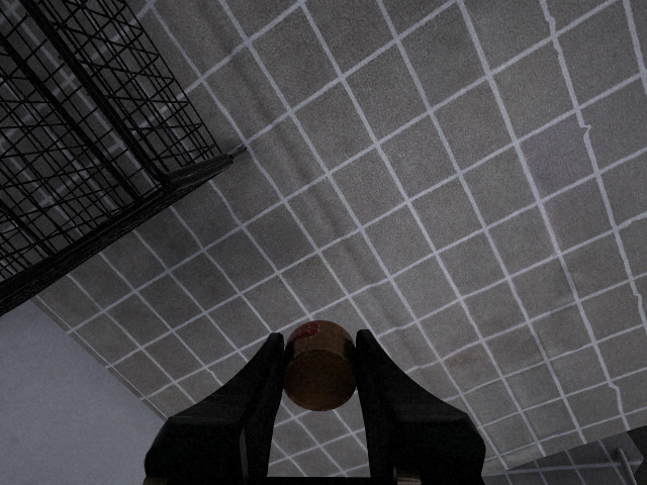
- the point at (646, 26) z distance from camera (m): 0.186
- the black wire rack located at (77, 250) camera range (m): 0.109
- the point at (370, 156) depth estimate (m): 0.223
